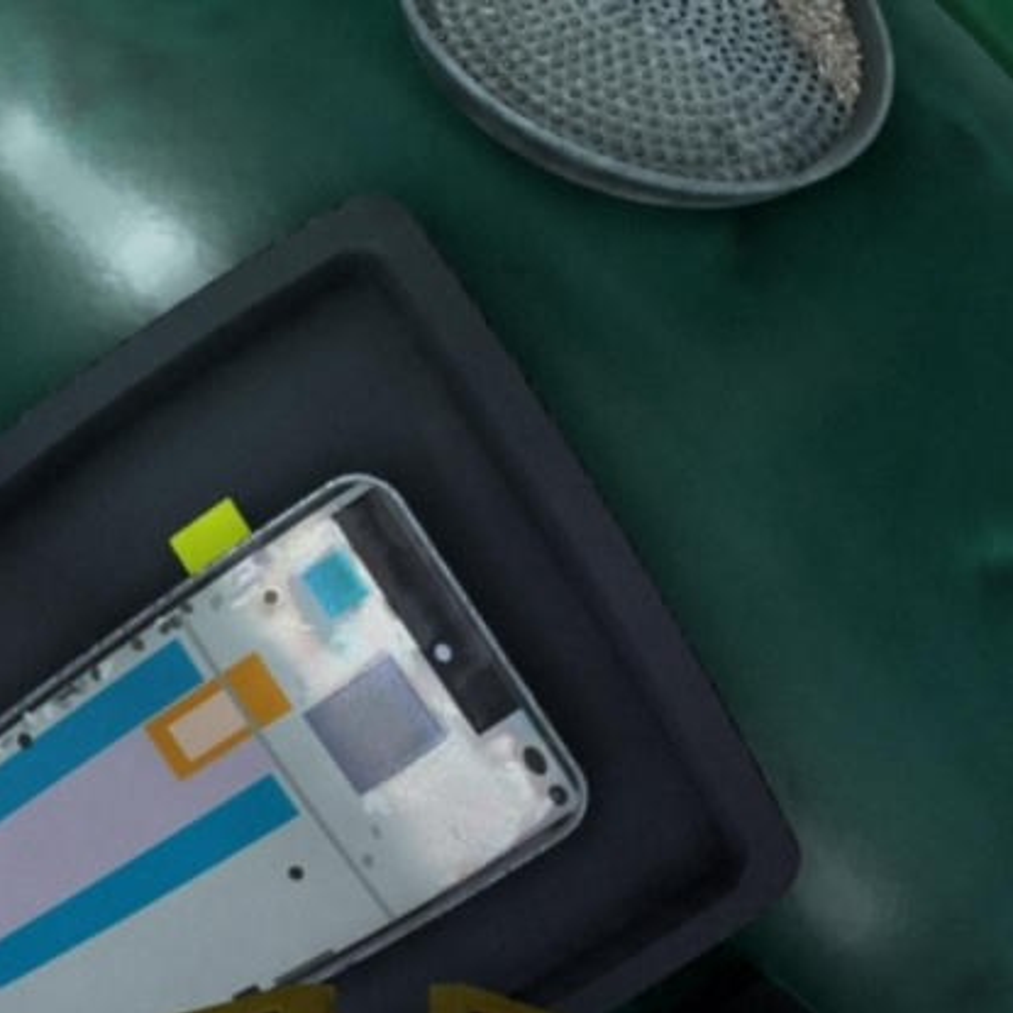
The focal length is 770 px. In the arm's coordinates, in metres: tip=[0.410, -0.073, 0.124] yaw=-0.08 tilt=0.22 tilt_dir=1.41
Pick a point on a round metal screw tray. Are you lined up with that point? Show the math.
Round metal screw tray: at (750, 111)
Going straight down, the gripper lands at: (394, 837)
Gap right in the image ≈ 0.077 m
Gap up in the image ≈ 0.152 m
Image right, in the arm's axes = (cos(yaw), sin(yaw)) = (cos(-0.08), sin(-0.08)) = (0.997, -0.080)
Image up, in the arm's axes = (-sin(yaw), cos(yaw)) = (0.080, 0.997)
Move = gap right · image right + gap up · image up = 0.077 · (0.997, -0.080) + 0.152 · (0.080, 0.997) = (0.089, 0.145) m
Goal = tip + move = (0.410, -0.073) + (0.089, 0.145) = (0.499, 0.072) m
Length of the move = √(0.089² + 0.145²) = 0.170 m
Lined up (within 0.02 m)? 0.170 ≥ 0.02, so no
